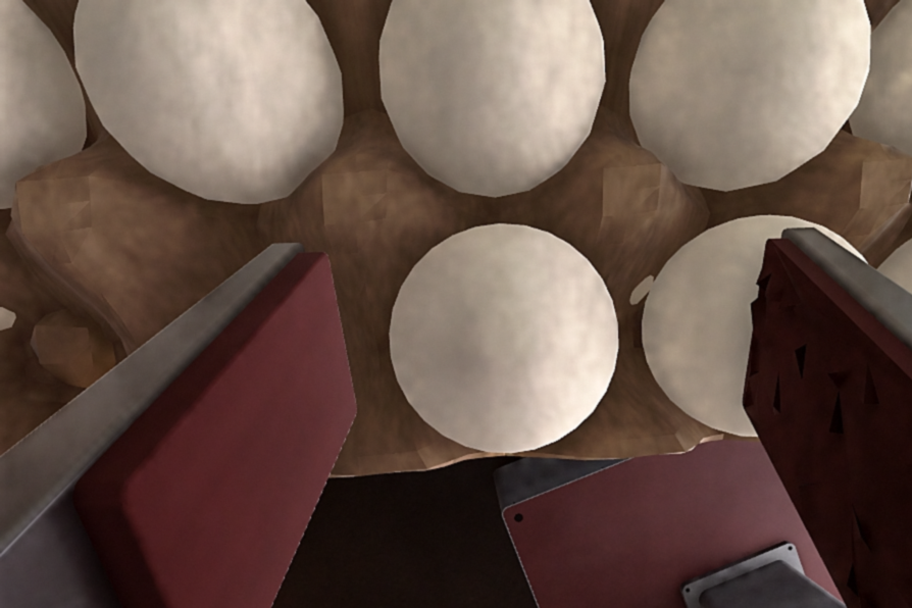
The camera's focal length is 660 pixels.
Query: is it lined up with the egg trays at pixel 52,342 within 5 centimetres or not
Result: No.
Query: is it lined up with the spot at 632,99 within 4.3 centimetres or not
Result: Yes.
Query: is it lined up with the spot at 52,88 within 4 centimetres or not
Result: No.
Query: is it lined up with the spot at 378,378 within 2.1 centimetres or not
Result: No.
Query: What's the left-right separation from the fingertips to the egg at pixel 521,321? Report lengths in cm.
Result: Left: 0.3 centimetres.
Query: The spot at 52,88: how far in front of the fingers, along the direction the hand points? Report lengths in cm.
Result: 5.3 centimetres.
Query: In the direction the fingers point, how far is the egg trays at pixel 52,342 ahead of the jaws? Report lengths in cm.
Result: 6.0 centimetres.
